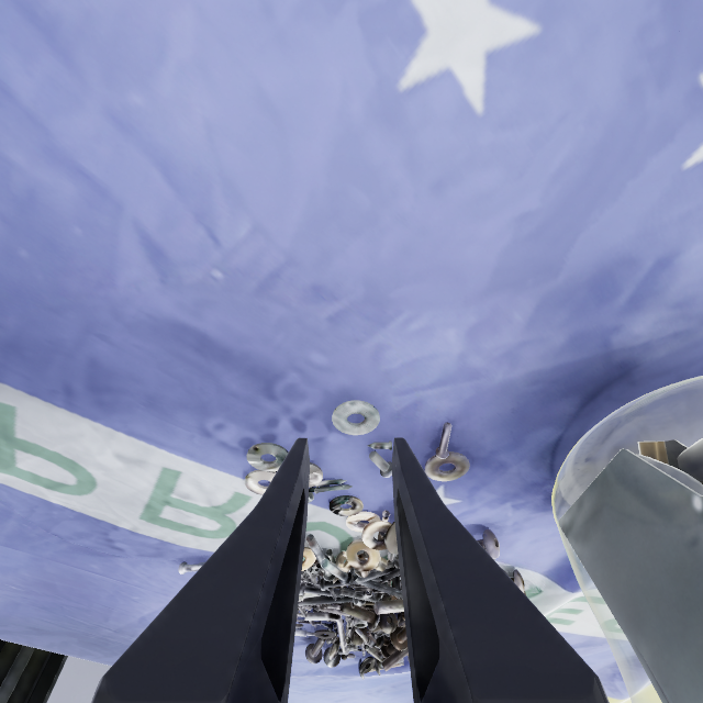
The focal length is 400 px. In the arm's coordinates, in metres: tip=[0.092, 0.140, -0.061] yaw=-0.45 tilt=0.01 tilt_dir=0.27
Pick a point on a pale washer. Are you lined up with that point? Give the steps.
Pale washer: pixel (341, 423)
Spot straight below the gripper: (350, 414)
Gap right in the image ≈ -0.005 m
Gap up in the image ≈ -0.002 m
Image right, in the arm's axes = (cos(yaw), sin(yaw)) = (cos(-0.45), sin(-0.45)) = (0.900, -0.435)
Image up, in the arm's axes = (-sin(yaw), cos(yaw)) = (0.435, 0.900)
Move = gap right × image right + gap up × image up = -0.005 × (0.900, -0.435) + (-0.002) × (0.435, 0.900) = (-0.005, 0.000) m
Goal = tip + move = (0.092, 0.140) + (-0.005, 0.000) = (0.087, 0.140) m
Length of the move = √((-0.005)² + 0.000²) = 0.005 m
Lined up (within 0.02 m)? 0.005 < 0.02, so yes
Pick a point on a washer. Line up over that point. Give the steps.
Washer: pixel (357, 508)
Spot straight below the gripper: (350, 414)
Gap right in the image ≈ 0.002 m
Gap up in the image ≈ -0.057 m
Image right, in the arm's axes = (cos(yaw), sin(yaw)) = (cos(-0.45), sin(-0.45)) = (0.900, -0.435)
Image up, in the arm's axes = (-sin(yaw), cos(yaw)) = (0.435, 0.900)
Move = gap right × image right + gap up × image up = 0.002 × (0.900, -0.435) + (-0.057) × (0.435, 0.900) = (-0.023, -0.052) m
Goal = tip + move = (0.092, 0.140) + (-0.023, -0.052) = (0.069, 0.088) m
Length of the move = √((-0.023)² + (-0.052)²) = 0.057 m
Lined up before the move (within 0.02 m)? 0.057 ≥ 0.02, so no
